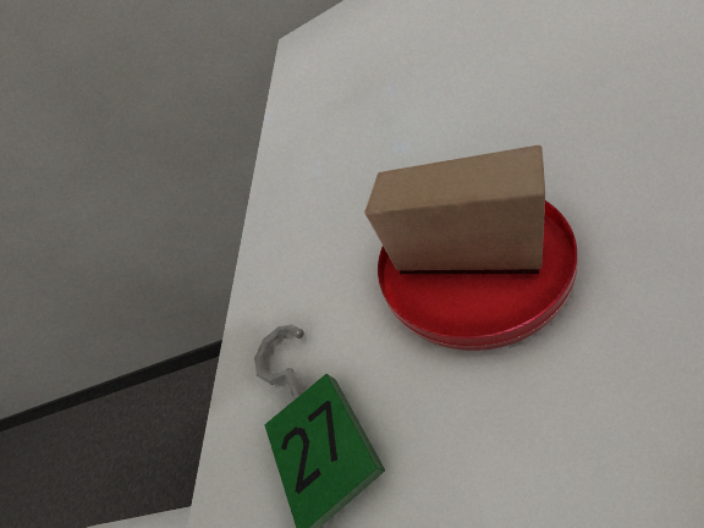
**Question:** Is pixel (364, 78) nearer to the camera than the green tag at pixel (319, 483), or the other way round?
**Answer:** The green tag at pixel (319, 483)

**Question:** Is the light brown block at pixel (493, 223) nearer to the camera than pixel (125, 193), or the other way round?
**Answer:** The light brown block at pixel (493, 223)

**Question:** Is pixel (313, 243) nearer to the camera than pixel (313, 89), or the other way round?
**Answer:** Pixel (313, 243)

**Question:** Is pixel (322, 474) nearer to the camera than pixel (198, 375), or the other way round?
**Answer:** Pixel (322, 474)

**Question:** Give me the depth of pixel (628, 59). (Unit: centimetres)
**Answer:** 13.6 cm

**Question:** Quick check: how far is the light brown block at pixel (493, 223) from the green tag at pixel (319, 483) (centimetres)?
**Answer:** 8.3 cm

